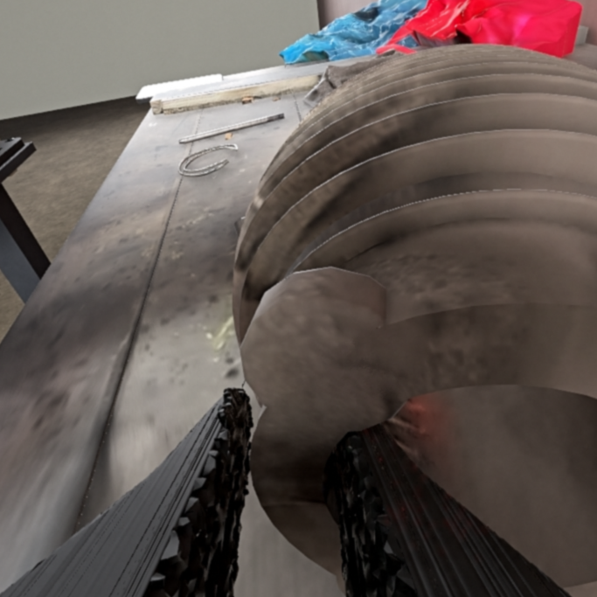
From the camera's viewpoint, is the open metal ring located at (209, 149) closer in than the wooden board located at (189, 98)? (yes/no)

yes

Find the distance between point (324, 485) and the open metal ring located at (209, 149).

17.7 in

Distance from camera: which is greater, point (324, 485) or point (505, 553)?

point (324, 485)

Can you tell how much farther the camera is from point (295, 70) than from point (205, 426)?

21.8 in

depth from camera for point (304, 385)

2.7 in

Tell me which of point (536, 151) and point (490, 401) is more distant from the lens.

point (490, 401)

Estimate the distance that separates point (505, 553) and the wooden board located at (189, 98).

26.0 in

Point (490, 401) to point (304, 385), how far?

3.4 in

